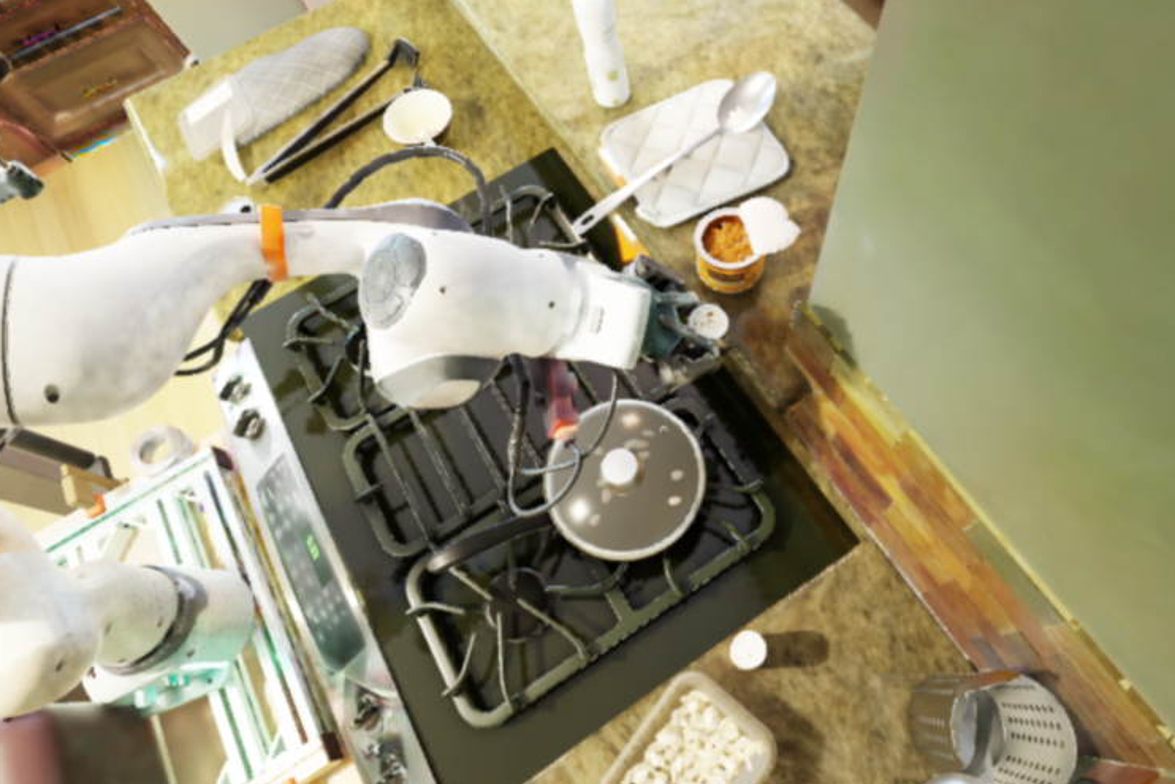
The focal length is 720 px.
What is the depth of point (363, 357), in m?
1.025
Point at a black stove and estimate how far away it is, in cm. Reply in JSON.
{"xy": [388, 540], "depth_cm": 93.7}
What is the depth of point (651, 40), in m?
1.082
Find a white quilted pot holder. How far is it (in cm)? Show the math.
Position in the image: (688, 190)
Opposite edges: (639, 203), (780, 144)
Size in pixels = √((780 - 639)² + (203 - 144)²) = 153 px
Actual size ≈ 21.0 cm
Depth = focal length · actual size / size in pixels = 720 · 21.0 / 153 = 98.8 cm
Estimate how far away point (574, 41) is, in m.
1.094
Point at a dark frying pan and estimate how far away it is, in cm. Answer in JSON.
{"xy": [441, 558], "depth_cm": 84.7}
